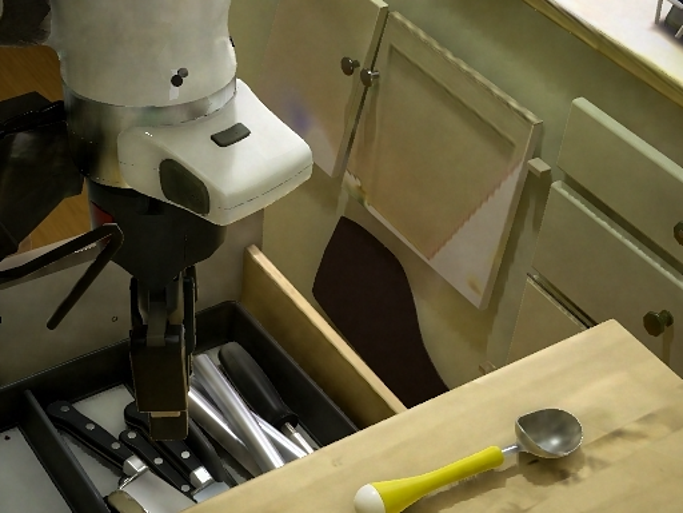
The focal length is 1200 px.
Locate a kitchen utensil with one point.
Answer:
(248,422)

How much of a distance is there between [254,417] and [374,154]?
0.883 metres

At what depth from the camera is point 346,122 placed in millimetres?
1918

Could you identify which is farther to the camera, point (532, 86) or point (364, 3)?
point (364, 3)

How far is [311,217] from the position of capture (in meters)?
2.154

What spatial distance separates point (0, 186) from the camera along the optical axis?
585 millimetres

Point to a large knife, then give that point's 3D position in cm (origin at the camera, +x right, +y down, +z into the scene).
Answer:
(155, 488), at (-15.8, 19.7, 102.3)

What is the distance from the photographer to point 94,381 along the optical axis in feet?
3.634

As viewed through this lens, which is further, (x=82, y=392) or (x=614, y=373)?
(x=82, y=392)

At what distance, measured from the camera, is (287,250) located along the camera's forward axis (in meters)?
2.276

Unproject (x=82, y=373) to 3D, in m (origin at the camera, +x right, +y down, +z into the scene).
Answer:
(-0.236, 0.106, 1.094)

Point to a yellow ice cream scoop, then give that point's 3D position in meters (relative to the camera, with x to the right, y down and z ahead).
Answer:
(550, 428), at (0.153, 0.125, 0.878)

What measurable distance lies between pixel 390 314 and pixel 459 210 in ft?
1.123

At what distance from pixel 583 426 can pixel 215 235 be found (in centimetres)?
37.7

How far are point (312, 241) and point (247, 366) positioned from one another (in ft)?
3.480

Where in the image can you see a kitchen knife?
(131,437)

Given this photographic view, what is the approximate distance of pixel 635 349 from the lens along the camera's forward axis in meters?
0.960

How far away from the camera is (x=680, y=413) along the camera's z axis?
35.83 inches

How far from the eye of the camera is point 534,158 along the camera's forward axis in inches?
62.22

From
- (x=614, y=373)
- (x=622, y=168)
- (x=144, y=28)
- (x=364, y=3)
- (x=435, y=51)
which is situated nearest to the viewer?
(x=144, y=28)

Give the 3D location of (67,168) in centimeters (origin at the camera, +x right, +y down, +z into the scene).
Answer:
(-13.8, -4.4, 60.7)
